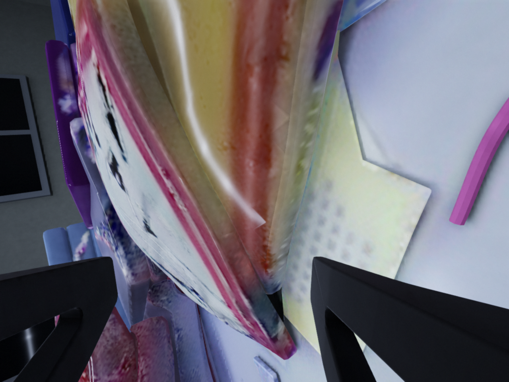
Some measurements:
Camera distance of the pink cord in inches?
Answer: Approx. 4.3 in
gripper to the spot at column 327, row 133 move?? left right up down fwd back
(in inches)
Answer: 2.5 in to the right, 1.5 in up, 4.5 in forward
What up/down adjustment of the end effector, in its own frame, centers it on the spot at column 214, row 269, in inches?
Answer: 3.0 in down
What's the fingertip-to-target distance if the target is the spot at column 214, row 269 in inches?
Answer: Approx. 5.9 in
